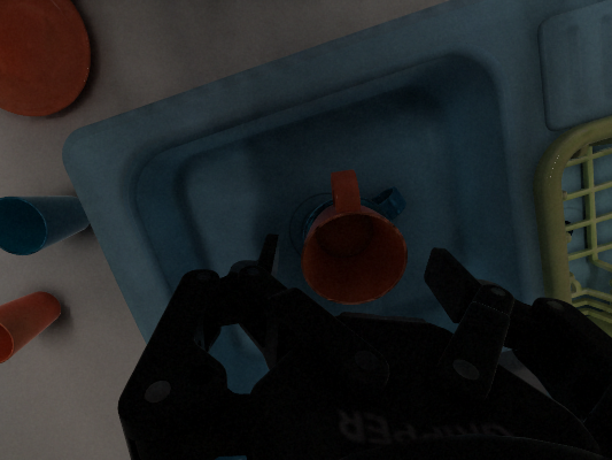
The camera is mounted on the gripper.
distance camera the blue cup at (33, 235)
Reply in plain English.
The blue cup at (33, 235) sits 206 millimeters from the camera.
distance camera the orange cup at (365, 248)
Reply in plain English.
The orange cup at (365, 248) sits 197 millimeters from the camera.
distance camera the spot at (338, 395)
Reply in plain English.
The spot at (338, 395) sits 69 millimeters from the camera.
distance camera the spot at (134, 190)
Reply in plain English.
The spot at (134, 190) sits 143 millimeters from the camera.
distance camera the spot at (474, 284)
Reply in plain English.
The spot at (474, 284) sits 124 millimeters from the camera.
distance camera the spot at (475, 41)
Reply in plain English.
The spot at (475, 41) sits 138 millimeters from the camera.
